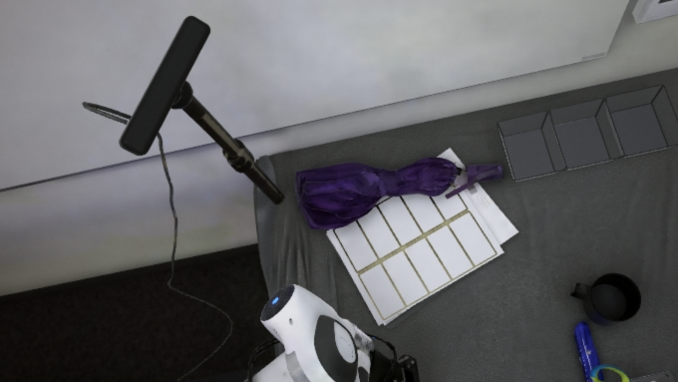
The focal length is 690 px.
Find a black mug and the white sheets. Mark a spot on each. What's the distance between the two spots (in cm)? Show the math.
Black mug: pixel (617, 292), depth ≈ 125.1 cm
White sheets: pixel (401, 234), depth ≈ 136.5 cm
Offset across the image ≈ 39.6 cm
Depth offset = 136.5 - 125.1 = 11.4 cm
Total distance = sqrt(offset across the image^2 + depth offset^2) = sqrt(39.6^2 + 11.4^2) = 41.2 cm
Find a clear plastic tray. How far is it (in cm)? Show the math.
Pixel: (586, 136)
Opposite edges: (504, 152), (675, 114)
Size in pixels = sqrt((675 - 504)^2 + (152 - 114)^2) = 175 px
Actual size ≈ 33.2 cm
Distance = focal length * actual size / size in pixels = 690 * 33.2 / 175 = 130.9 cm
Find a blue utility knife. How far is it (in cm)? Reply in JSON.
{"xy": [585, 349], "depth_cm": 124.0}
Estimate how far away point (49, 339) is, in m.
2.146
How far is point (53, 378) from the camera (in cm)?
210.3
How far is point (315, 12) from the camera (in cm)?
100.3
